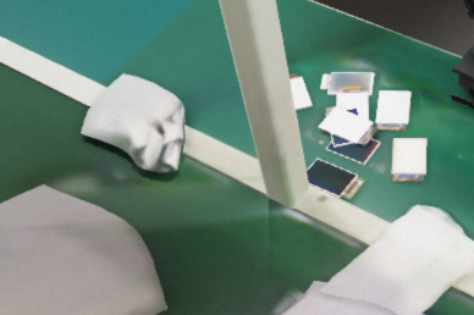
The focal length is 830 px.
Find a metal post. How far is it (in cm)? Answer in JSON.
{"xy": [262, 105], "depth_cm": 93.9}
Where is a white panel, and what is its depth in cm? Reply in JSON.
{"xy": [387, 115], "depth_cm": 116.7}
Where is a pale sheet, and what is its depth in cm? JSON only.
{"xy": [64, 261], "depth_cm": 101.8}
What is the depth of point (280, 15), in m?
1.321
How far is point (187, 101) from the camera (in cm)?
121.5
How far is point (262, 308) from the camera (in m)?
0.998
